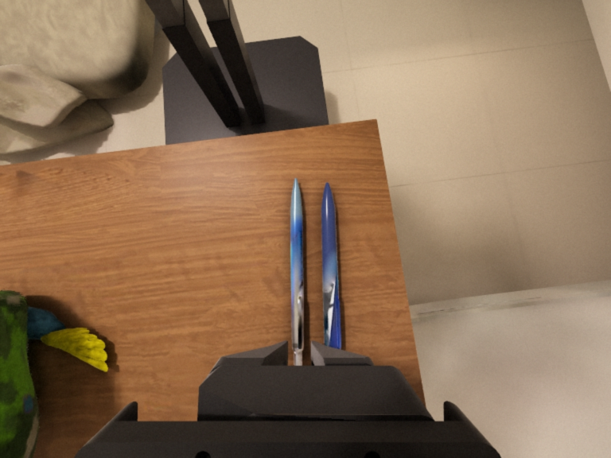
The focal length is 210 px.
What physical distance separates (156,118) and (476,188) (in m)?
1.595

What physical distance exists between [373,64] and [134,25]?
3.578 ft

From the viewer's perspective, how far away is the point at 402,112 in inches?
41.50

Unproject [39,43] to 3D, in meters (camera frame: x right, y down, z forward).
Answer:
(-1.054, -0.736, 0.848)

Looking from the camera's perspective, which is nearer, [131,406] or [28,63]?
[131,406]

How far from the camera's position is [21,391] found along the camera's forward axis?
0.439ft

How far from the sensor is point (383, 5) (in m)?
1.125

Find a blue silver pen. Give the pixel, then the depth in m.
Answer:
(296,285), 0.161 m

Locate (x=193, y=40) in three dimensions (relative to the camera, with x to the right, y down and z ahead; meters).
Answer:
(-0.247, -0.416, 0.473)

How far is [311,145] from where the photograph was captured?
0.603ft

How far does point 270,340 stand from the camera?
166mm

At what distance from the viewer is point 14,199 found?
0.183 metres

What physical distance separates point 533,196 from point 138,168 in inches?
57.27

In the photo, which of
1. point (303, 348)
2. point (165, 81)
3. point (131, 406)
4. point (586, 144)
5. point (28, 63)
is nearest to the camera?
point (131, 406)

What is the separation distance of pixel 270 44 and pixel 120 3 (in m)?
0.680

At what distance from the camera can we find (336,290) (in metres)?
0.161

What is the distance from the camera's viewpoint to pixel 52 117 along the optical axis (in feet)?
2.833

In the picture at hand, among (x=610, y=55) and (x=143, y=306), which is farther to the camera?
(x=610, y=55)
